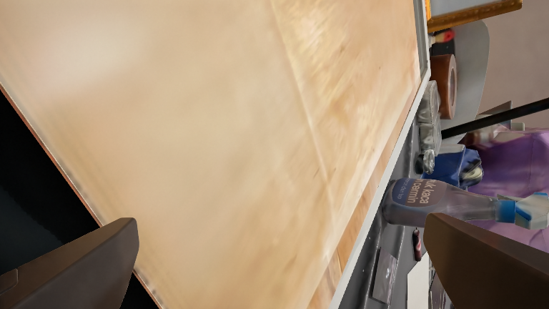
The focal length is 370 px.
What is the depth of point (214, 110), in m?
0.19
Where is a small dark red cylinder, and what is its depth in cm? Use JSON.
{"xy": [415, 235], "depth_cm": 70.2}
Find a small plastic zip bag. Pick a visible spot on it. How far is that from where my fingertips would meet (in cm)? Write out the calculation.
Where the fingertips would meet: pixel (284, 231), depth: about 11.1 cm
Small plastic zip bag: pixel (382, 269), depth: about 52.8 cm
Ahead = object depth - fingertip depth = 52.8 - 11.1 = 41.7 cm
Right of the fingertips: about 15.3 cm
Down from the fingertips: about 14.2 cm
Total distance = sqrt(ahead^2 + right^2 + down^2) = sqrt(41.7^2 + 15.3^2 + 14.2^2) = 46.6 cm
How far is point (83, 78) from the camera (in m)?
0.13
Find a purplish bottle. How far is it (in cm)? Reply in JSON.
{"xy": [404, 202], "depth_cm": 51.5}
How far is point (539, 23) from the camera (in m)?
1.13
